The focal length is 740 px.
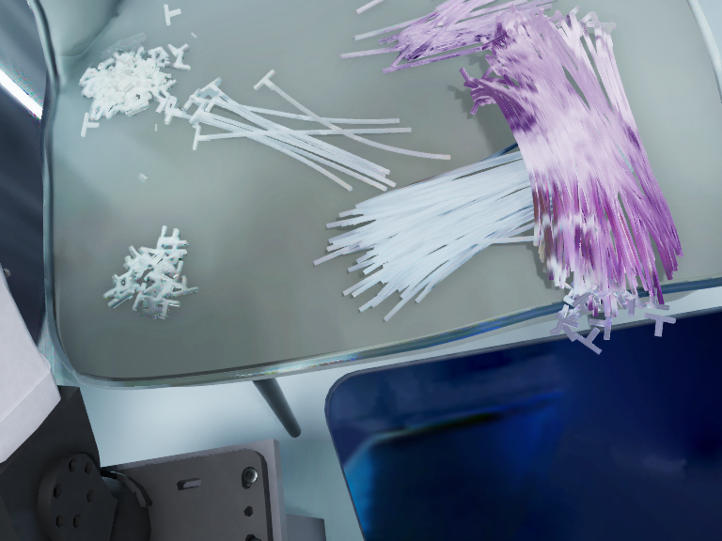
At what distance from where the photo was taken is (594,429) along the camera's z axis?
1.650 ft

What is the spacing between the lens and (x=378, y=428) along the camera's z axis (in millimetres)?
531

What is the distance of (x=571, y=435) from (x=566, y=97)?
0.227 meters

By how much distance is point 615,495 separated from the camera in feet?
1.596

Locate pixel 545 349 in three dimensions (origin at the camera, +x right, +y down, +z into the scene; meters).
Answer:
(0.131, 0.057, 0.528)

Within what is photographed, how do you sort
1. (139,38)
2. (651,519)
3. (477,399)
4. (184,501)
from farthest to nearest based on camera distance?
(139,38) > (477,399) > (651,519) > (184,501)

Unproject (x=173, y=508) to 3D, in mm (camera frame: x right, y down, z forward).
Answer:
(-108, 138, 429)

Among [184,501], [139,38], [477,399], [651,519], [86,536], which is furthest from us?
[139,38]

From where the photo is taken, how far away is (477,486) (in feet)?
1.656

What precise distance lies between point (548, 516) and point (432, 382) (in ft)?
0.386

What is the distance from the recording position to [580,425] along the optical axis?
50.6cm

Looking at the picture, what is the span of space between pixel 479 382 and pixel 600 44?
0.784 feet

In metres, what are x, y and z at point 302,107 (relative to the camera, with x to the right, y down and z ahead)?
(-0.040, -0.111, 0.507)

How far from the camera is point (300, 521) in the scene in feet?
2.524

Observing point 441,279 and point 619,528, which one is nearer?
point 441,279

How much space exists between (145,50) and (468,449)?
1.212ft

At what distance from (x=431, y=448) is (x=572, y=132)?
0.777 feet

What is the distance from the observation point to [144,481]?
17.24 inches

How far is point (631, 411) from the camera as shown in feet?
1.648

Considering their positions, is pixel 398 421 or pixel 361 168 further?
pixel 398 421

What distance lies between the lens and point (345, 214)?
461 mm

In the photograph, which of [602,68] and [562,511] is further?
[562,511]

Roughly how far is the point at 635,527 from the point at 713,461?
0.218 feet
